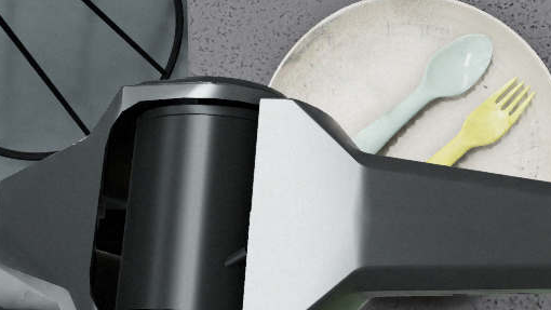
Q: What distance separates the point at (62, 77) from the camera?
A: 153.8 centimetres
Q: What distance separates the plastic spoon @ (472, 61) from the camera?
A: 59.6 centimetres
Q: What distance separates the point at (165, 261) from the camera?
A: 29.8 centimetres
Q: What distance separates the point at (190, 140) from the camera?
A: 30.7 centimetres
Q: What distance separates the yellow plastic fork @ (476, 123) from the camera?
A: 58.6 centimetres
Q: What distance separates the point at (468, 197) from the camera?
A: 29.4 centimetres
